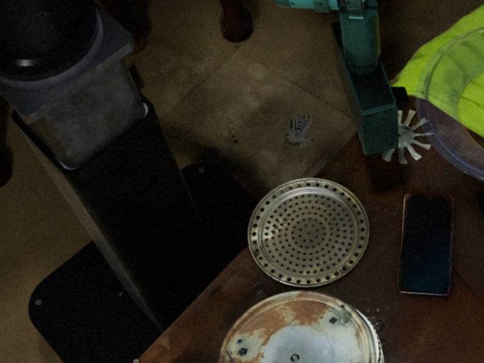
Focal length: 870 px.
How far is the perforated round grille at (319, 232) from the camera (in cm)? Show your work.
Real span ≈ 17.2 cm
Endpoints: (248, 232), (369, 232)
Span in the image = 369 - 248 = 121 px
Depth = focal length × real span / span in the image = 870 × 17.2 / 121 = 123.7 cm
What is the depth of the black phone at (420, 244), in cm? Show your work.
Real span ≈ 7.4 cm
Endpoints: (399, 243), (453, 246)
Span in the image = √((453 - 399)² + (246 - 243)²) = 54 px
Depth = focal length × real span / span in the image = 870 × 7.4 / 54 = 119.2 cm
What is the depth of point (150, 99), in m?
2.342
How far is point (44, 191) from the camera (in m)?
2.226
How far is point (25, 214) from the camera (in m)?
2.196
